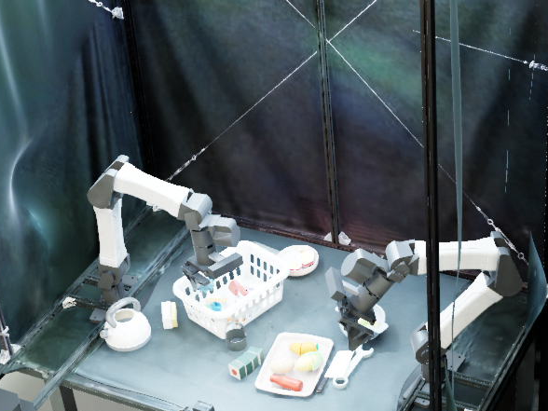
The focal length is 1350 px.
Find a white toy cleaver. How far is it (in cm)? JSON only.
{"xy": [340, 363], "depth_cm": 337.4}
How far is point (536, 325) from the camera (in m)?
3.42
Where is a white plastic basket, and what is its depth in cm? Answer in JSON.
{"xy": [267, 295], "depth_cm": 354.3}
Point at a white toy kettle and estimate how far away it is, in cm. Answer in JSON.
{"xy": [130, 323], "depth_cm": 350.1}
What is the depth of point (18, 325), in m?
3.57
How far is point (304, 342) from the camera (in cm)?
340.6
